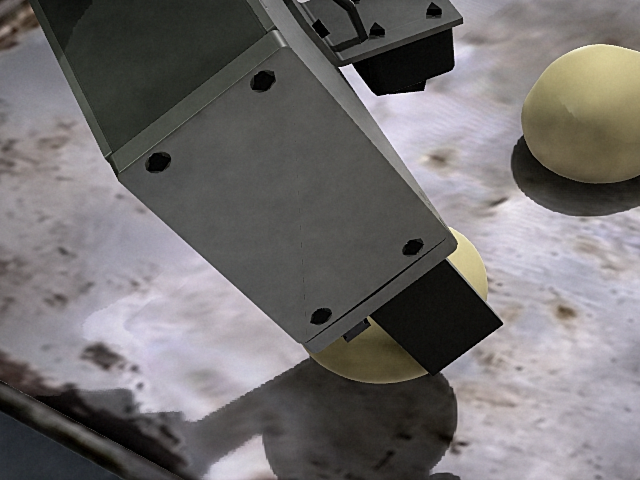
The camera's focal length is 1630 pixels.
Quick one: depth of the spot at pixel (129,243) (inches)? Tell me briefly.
The depth is 22.6 inches.
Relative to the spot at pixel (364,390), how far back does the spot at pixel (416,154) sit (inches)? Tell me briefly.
That's about 3.5 inches.
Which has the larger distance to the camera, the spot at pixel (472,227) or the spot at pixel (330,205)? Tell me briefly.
The spot at pixel (472,227) is deeper.
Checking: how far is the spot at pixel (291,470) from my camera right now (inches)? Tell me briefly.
It's roughly 19.5 inches from the lens.
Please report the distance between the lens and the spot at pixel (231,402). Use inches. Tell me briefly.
Looks like 20.3 inches.
